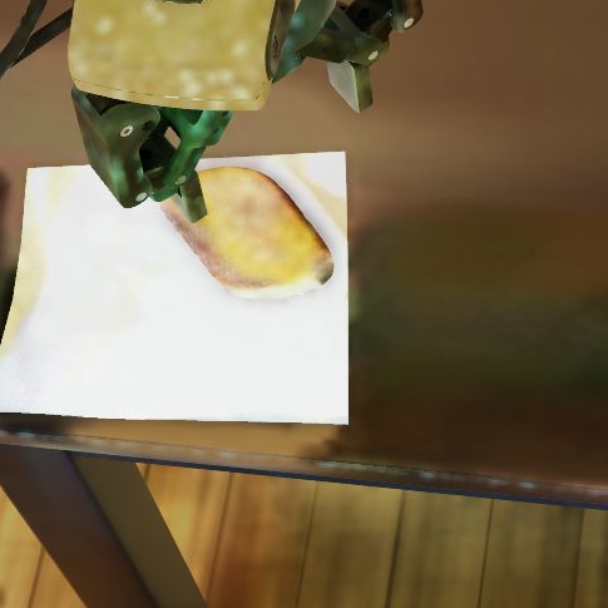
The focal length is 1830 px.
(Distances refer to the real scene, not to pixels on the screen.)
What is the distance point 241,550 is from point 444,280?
776mm

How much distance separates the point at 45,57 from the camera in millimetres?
1085

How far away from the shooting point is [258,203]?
1.016 metres

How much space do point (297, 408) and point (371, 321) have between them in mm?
64

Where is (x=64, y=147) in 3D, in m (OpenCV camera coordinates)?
(-0.138, -0.090, 1.056)

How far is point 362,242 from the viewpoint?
100.8 centimetres

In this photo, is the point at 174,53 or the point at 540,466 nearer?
the point at 174,53

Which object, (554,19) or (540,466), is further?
(554,19)

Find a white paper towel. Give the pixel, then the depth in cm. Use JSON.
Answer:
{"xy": [102, 324], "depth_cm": 99.7}

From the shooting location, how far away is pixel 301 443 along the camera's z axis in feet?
3.147

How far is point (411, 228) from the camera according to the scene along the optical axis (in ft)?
3.310

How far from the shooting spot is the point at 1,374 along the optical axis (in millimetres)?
984

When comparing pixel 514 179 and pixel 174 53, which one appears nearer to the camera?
pixel 174 53

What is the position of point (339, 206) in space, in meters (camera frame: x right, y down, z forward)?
(0.019, -0.054, 1.018)

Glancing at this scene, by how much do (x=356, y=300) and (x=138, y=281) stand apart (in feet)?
0.398

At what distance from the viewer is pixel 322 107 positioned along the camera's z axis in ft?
3.444

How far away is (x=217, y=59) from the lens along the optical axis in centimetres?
56.9

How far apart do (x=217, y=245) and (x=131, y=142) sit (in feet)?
1.076
